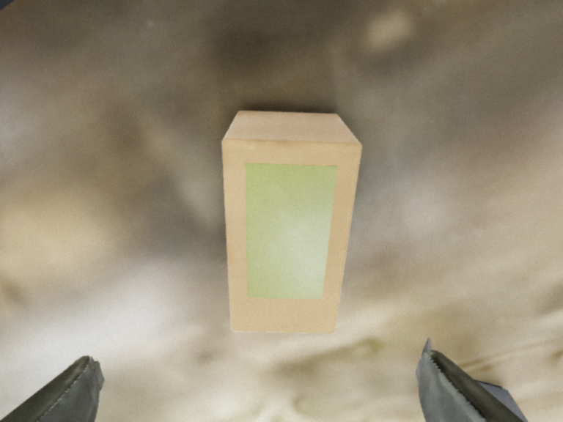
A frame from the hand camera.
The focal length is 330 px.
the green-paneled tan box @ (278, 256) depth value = 17 cm
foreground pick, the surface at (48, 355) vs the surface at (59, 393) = the surface at (59, 393)
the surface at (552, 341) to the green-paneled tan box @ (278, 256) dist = 28 cm
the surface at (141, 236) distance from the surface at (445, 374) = 21 cm
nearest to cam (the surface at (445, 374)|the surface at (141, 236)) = the surface at (445, 374)
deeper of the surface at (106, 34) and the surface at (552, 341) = the surface at (552, 341)
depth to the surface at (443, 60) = 19 cm
